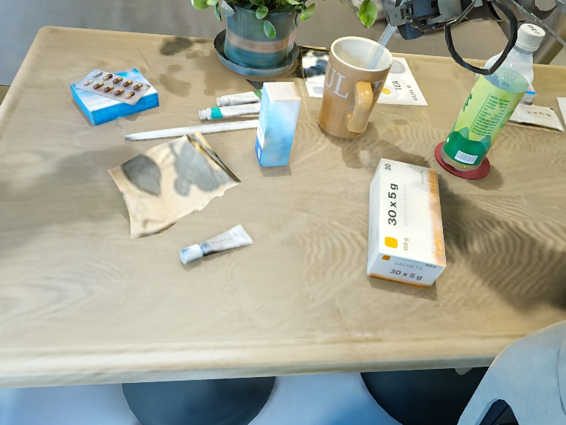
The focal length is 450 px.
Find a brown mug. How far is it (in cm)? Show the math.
Pixel: (346, 119)
Edges: (341, 137), (365, 38)
Apparent span = √((365 - 341)² + (137 - 38)²) = 102 px
True span ≈ 14.9 cm
Depth = focal length · true span / apparent span = 450 · 14.9 / 102 = 65.7 cm
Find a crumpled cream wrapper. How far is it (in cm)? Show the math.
Pixel: (148, 193)
Edges: (153, 147), (188, 214)
Apparent span = √((188 - 153)² + (214 - 147)²) = 76 px
True span ≈ 9.9 cm
Depth = focal length · true span / apparent span = 450 · 9.9 / 76 = 58.6 cm
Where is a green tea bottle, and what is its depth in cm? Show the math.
Pixel: (491, 95)
Edges: (452, 165), (523, 49)
Apparent span = √((523 - 452)² + (165 - 49)²) = 136 px
True span ≈ 18.5 cm
Depth = focal length · true span / apparent span = 450 · 18.5 / 136 = 61.2 cm
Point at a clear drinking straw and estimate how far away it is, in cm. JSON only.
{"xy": [390, 29], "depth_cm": 59.0}
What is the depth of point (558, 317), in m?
0.55
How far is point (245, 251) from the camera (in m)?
0.55
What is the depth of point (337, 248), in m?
0.57
